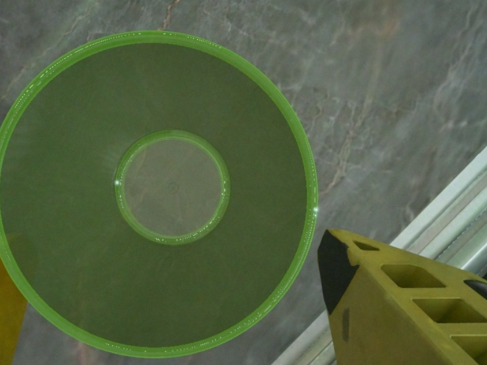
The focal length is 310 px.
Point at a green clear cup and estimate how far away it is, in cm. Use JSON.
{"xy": [187, 148], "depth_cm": 16.1}
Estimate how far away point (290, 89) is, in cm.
16.8
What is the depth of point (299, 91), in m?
0.17
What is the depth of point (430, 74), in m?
0.17
